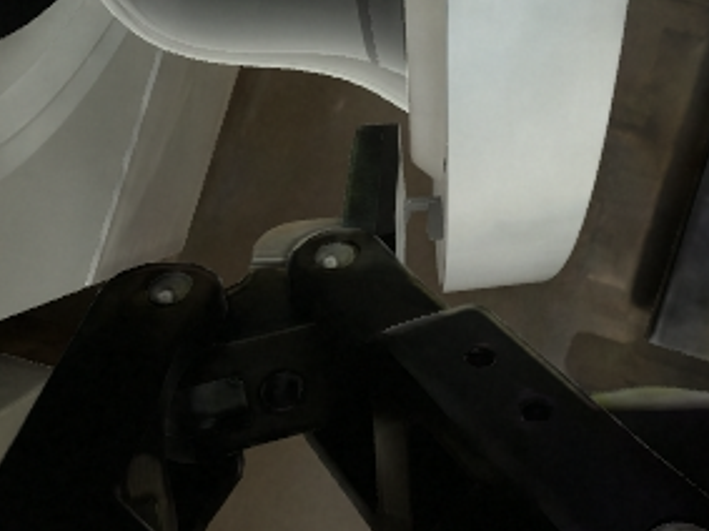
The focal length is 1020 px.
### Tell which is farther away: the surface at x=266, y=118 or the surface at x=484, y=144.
The surface at x=266, y=118

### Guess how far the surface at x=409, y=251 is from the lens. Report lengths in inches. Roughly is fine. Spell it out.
Thirty-eight inches

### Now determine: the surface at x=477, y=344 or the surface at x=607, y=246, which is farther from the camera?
The surface at x=607, y=246

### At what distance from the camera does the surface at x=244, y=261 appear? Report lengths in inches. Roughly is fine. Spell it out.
Thirty-eight inches

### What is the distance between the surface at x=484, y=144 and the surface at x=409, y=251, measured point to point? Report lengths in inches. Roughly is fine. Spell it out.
Twenty-eight inches

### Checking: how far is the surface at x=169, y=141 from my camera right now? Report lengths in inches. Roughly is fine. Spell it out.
Twenty-nine inches

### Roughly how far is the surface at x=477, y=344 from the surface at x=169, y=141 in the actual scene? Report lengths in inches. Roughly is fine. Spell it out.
Twenty-six inches

